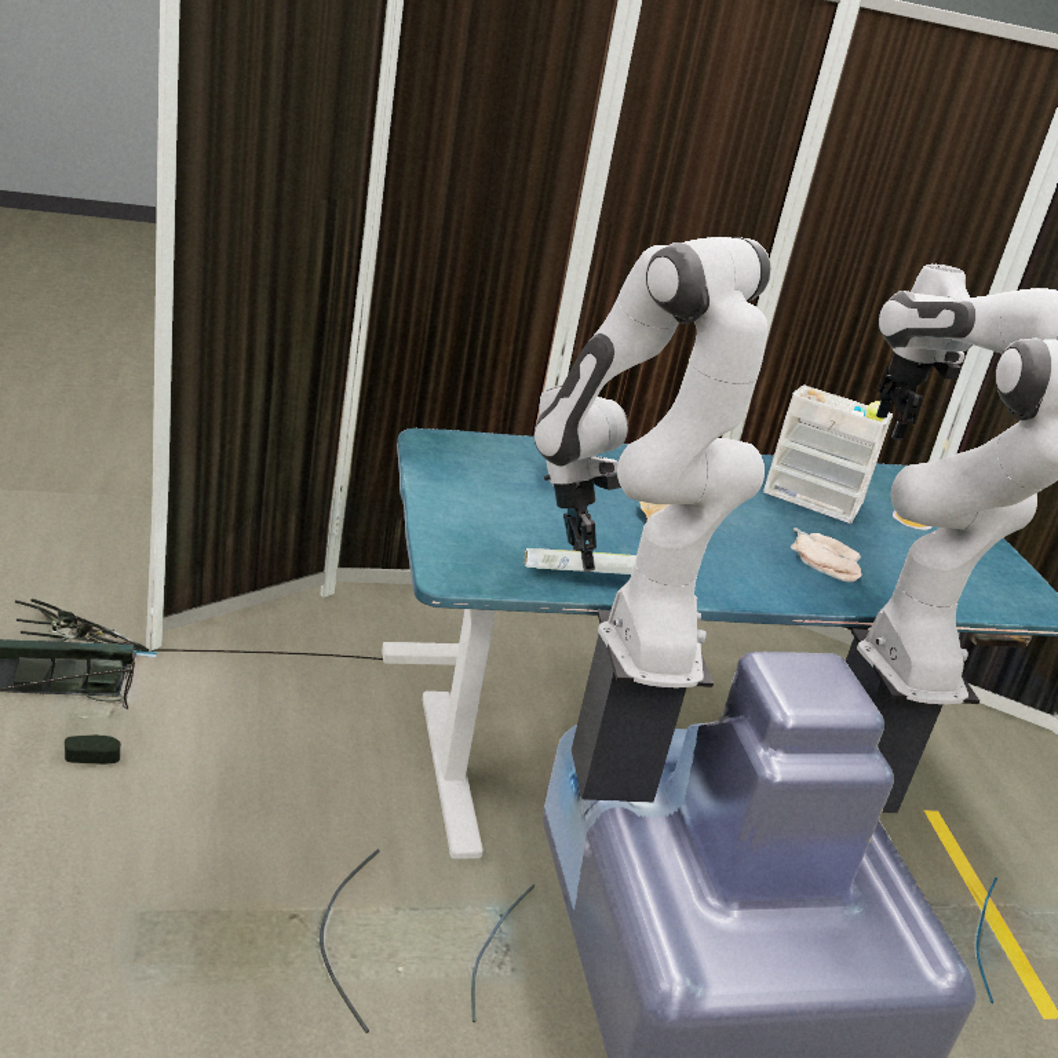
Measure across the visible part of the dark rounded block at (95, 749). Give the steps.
Physical size ≈ 11.7 cm
Edges: (65, 749), (120, 749)
Size in pixels = 120 - 65 = 55 px
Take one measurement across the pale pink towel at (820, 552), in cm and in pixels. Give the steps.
Physical size ≈ 14.7 cm
Edges: (794, 541), (860, 570)
Size in pixels = sqrt((860 - 794)^2 + (570 - 541)^2) = 72 px
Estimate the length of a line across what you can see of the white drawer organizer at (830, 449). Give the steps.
Physical size ≈ 25.8 cm
Edges: (808, 508), (845, 398)
Size in pixels = sqrt((845 - 808)^2 + (508 - 398)^2) = 116 px
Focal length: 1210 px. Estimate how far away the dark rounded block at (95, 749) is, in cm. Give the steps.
Distance = focal length * physical size / size in pixels = 1210 * 11.7 / 55 = 257.4 cm
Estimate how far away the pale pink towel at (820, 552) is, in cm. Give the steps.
Distance = focal length * physical size / size in pixels = 1210 * 14.7 / 72 = 247.0 cm
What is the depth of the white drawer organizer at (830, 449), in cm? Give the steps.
Distance = focal length * physical size / size in pixels = 1210 * 25.8 / 116 = 269.1 cm
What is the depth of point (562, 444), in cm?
207.7
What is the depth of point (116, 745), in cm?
269.5
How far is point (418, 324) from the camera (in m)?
3.082
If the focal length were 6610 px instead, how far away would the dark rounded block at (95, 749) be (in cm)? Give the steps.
Distance = focal length * physical size / size in pixels = 6610 * 11.7 / 55 = 1406.1 cm
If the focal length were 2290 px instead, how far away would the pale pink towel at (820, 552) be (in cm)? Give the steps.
Distance = focal length * physical size / size in pixels = 2290 * 14.7 / 72 = 467.5 cm
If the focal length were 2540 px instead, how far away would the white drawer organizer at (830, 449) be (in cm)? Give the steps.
Distance = focal length * physical size / size in pixels = 2540 * 25.8 / 116 = 564.9 cm
